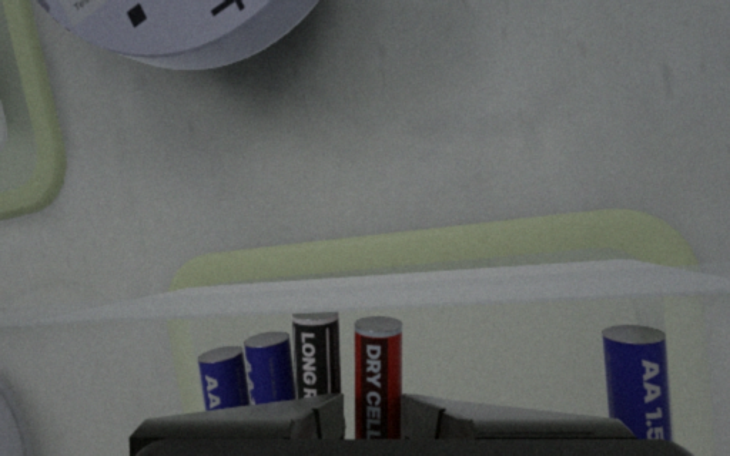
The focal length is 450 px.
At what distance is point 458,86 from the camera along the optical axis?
0.13m

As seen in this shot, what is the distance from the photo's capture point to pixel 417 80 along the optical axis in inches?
5.19

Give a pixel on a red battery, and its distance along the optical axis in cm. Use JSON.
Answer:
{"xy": [378, 378], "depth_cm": 12.5}

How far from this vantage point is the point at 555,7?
12.1 cm

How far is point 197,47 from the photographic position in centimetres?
10.5

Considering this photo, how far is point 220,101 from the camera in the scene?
0.15 m

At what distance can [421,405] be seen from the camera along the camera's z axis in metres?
0.09

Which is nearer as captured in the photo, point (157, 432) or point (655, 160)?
point (157, 432)

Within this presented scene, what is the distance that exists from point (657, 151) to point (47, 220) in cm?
20.4

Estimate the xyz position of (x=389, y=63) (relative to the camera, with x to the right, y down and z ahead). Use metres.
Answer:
(0.007, -0.049, 0.133)

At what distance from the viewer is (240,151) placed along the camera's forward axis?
0.15 meters

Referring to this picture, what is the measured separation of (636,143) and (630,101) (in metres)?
0.01

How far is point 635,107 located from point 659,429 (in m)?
0.08

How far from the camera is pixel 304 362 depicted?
13.0 cm

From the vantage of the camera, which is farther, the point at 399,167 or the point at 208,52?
the point at 399,167

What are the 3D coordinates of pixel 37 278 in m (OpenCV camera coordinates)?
(-0.127, 0.020, 0.175)

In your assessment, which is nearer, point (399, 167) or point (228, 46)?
point (228, 46)
